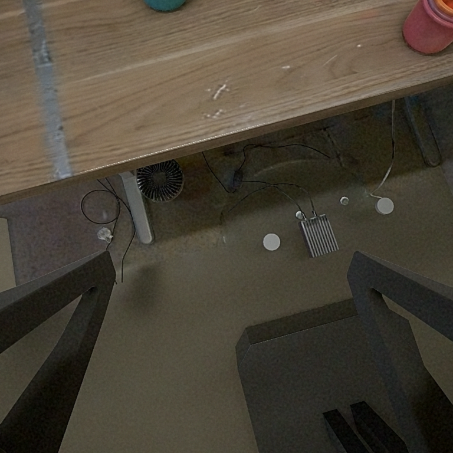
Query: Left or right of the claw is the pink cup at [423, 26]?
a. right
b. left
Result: a. right
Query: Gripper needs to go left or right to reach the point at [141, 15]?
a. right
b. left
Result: b. left
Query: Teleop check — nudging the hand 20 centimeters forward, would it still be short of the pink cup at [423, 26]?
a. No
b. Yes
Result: b. Yes
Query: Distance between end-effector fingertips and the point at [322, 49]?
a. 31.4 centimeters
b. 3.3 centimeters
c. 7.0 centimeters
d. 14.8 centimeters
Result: a. 31.4 centimeters
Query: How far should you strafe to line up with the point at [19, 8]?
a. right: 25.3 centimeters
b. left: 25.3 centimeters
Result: b. left: 25.3 centimeters
